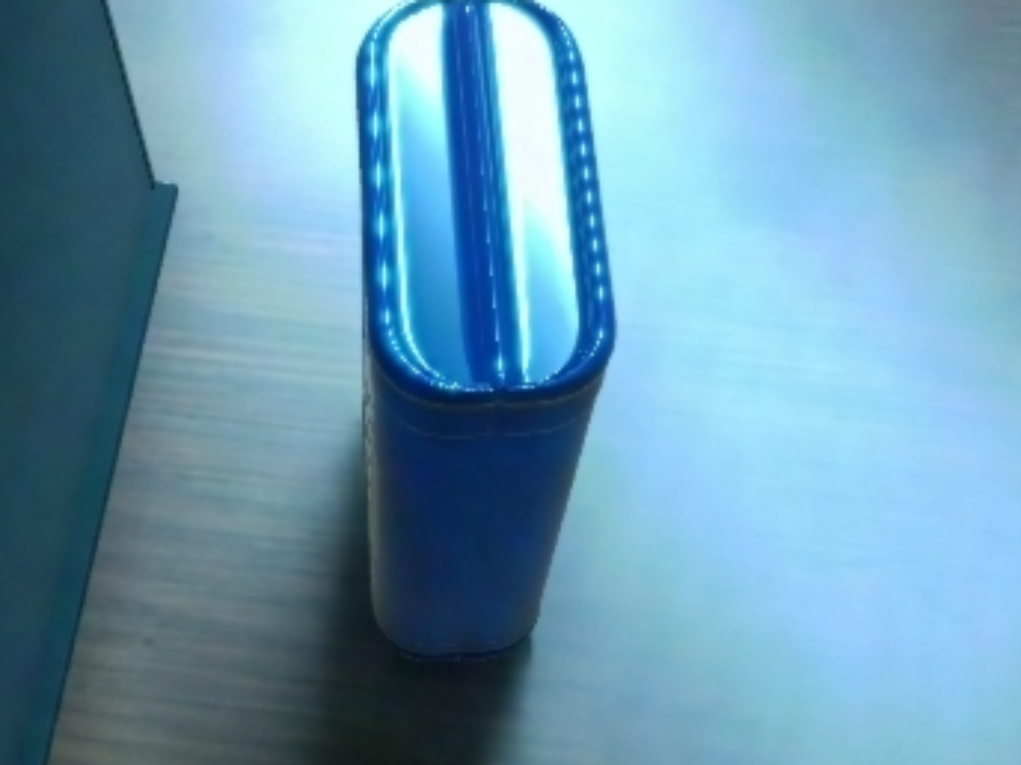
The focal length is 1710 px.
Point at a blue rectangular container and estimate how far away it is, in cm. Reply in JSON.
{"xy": [455, 203], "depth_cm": 15.1}
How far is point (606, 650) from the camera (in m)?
0.21
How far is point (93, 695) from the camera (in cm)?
20.7
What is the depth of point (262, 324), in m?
0.23
